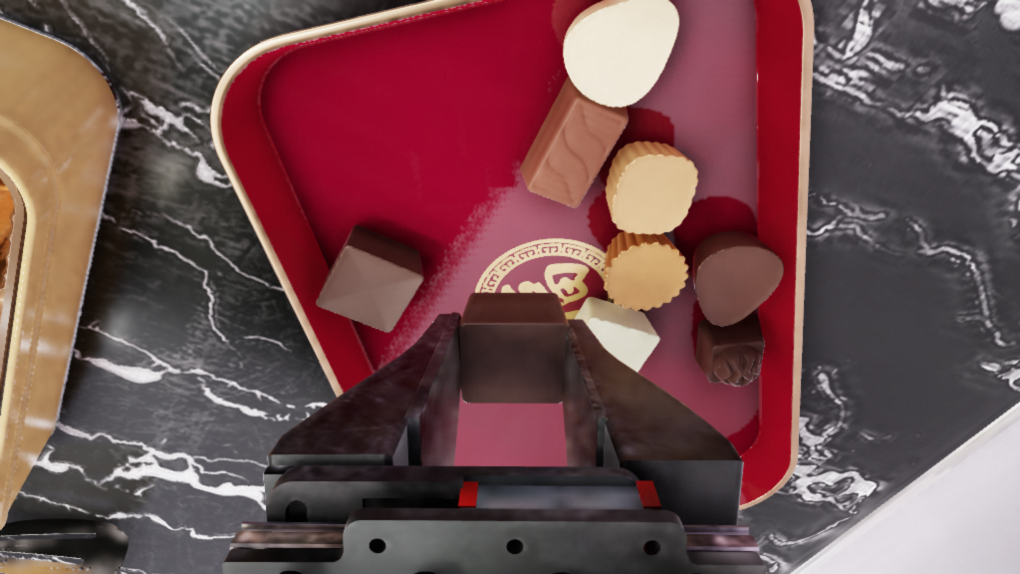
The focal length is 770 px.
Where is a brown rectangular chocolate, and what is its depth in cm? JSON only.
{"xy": [582, 124], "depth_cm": 22.4}
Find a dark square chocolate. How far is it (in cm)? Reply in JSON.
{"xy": [533, 325], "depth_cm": 19.0}
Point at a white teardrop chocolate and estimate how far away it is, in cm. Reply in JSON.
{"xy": [640, 40], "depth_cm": 20.9}
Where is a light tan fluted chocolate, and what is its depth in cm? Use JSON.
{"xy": [640, 193], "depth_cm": 23.6}
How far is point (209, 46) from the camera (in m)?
0.22
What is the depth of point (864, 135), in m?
0.25
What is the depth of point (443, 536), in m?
0.11
